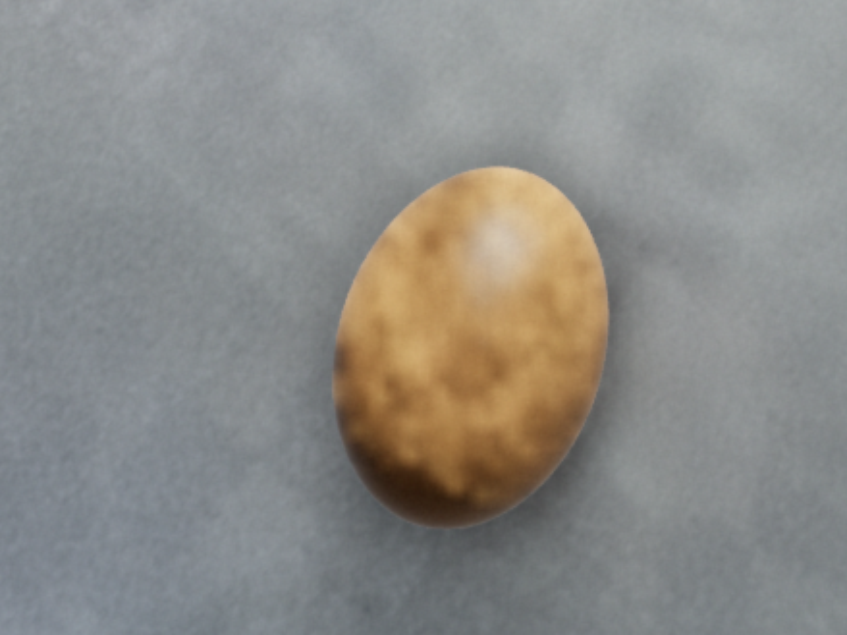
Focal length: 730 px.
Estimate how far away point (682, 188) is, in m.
0.145
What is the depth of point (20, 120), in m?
0.167
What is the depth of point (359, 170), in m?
0.154
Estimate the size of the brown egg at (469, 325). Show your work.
Physical size ≈ 5.4 cm
Endpoints: (469, 170), (469, 526)
Size in pixels = 526 - 170 = 356 px
